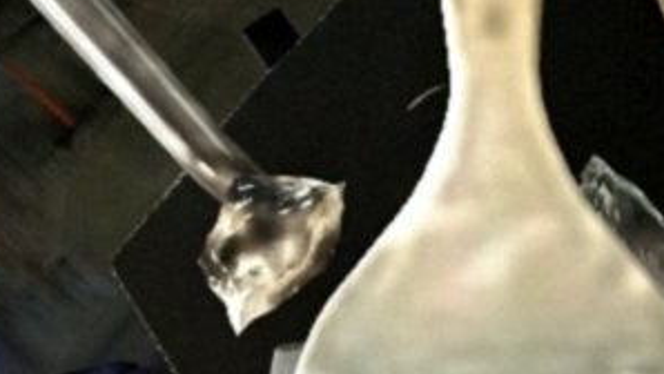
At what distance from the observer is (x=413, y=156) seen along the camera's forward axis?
16.2cm

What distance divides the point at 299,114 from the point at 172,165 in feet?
2.730

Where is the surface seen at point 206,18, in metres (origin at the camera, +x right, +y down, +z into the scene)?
(-0.205, -0.289, 1.011)

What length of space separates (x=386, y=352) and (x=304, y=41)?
128 mm

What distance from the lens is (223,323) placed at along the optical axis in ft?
0.536

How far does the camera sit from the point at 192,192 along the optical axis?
6.81 inches

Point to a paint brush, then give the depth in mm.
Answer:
[486,341], 63 mm

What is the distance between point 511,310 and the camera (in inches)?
2.49

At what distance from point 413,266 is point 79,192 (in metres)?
1.007

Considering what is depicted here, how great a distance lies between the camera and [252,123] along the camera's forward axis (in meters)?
0.174

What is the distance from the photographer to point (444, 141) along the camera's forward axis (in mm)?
69

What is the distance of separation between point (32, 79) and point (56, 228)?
0.865ft

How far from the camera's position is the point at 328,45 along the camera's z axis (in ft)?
0.570

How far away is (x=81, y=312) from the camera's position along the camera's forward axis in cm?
94.9

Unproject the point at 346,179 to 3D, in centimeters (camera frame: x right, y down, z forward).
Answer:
(0.5, -0.2, 16.5)
